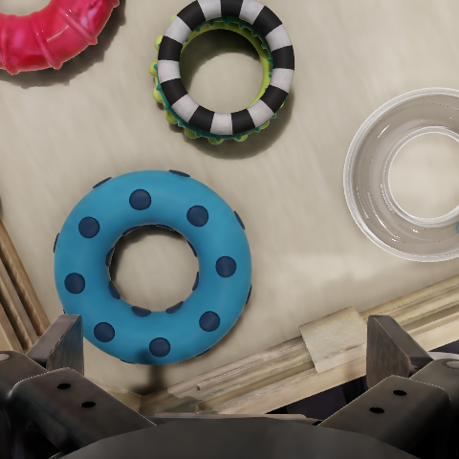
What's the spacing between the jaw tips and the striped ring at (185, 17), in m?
0.142 metres

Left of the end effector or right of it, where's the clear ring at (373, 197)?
right

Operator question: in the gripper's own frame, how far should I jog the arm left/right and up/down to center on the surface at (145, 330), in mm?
left 37 millimetres; down 25 millimetres

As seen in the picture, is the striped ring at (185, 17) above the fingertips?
yes

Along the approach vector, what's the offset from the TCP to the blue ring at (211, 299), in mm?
86 millimetres

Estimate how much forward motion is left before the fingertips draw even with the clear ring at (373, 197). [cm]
9.2 centimetres

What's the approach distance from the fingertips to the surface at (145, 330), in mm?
88 millimetres

